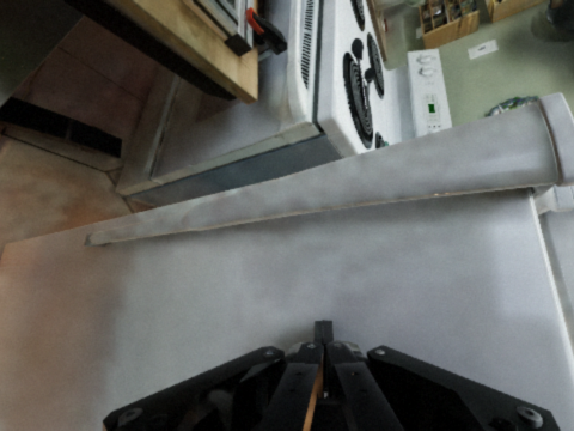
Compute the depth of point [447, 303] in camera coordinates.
4.4 in
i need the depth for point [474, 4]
37.3 in
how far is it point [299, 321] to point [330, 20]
24.5 in
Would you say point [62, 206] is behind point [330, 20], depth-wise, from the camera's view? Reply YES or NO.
YES
